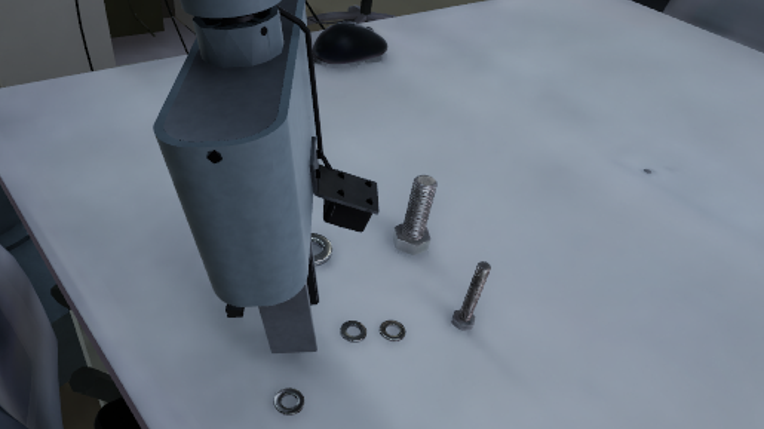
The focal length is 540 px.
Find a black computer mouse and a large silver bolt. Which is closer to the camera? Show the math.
Black computer mouse: at (341, 40), depth ≈ 70.7 cm
Large silver bolt: at (408, 235), depth ≈ 46.0 cm
Compare the depths: 46.0 < 70.7
Answer: large silver bolt
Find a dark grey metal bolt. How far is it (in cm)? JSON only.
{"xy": [469, 305], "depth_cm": 39.6}
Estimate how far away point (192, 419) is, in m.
0.33
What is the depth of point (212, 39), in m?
0.22
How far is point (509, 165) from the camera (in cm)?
59.1
